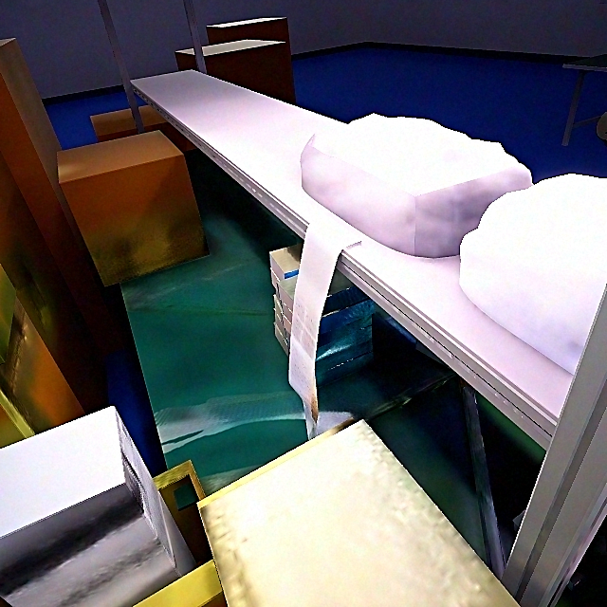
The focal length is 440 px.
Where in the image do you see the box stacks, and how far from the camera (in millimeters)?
(356, 358), 1028 millimeters

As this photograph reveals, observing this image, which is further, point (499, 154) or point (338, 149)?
point (338, 149)

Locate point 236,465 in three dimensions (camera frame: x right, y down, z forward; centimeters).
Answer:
(-13.3, 32.2, 87.6)

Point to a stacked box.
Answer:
[337,321]

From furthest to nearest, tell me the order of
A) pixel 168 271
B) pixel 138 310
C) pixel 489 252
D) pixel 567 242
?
pixel 168 271
pixel 138 310
pixel 489 252
pixel 567 242

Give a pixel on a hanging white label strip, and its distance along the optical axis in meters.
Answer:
(318, 279), 0.716 meters

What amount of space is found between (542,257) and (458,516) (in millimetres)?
541

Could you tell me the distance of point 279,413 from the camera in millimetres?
973

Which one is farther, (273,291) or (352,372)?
(273,291)

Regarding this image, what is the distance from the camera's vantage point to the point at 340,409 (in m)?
0.96

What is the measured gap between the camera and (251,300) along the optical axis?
134.3cm

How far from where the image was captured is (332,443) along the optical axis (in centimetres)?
62.7

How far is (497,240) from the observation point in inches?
18.20

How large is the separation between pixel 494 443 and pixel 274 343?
56.9 centimetres

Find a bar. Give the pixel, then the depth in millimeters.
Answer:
(484,478), 790 millimeters

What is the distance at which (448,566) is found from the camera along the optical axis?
1.488 ft

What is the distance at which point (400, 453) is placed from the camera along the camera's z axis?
87.6 centimetres

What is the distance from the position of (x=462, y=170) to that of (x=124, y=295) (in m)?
1.17

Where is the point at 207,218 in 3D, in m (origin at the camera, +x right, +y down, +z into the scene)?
(-0.412, -0.363, 1.879)

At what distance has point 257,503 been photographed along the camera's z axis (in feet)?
1.85

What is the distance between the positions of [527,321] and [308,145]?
539mm

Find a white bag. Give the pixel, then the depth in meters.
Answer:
(363, 168), 0.663 meters
